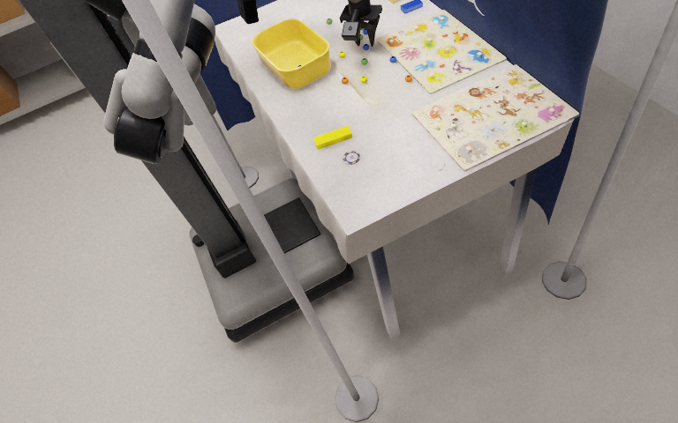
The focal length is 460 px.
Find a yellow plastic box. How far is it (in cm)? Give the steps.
Pixel: (283, 55)
Endpoints: (266, 67), (322, 37)
Size in pixels = √((322 - 266)² + (67 - 37)²) = 64 px
Actual size ≈ 17.9 cm
Distance from the camera = focal length × actual size / size in pixels = 460 × 17.9 / 64 = 128.7 cm
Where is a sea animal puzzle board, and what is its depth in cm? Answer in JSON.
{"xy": [445, 69], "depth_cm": 118.4}
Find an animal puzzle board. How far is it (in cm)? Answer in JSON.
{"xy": [469, 126], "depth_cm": 104.8}
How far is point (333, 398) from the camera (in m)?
1.472
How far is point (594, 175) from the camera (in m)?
1.795
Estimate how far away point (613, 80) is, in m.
2.080
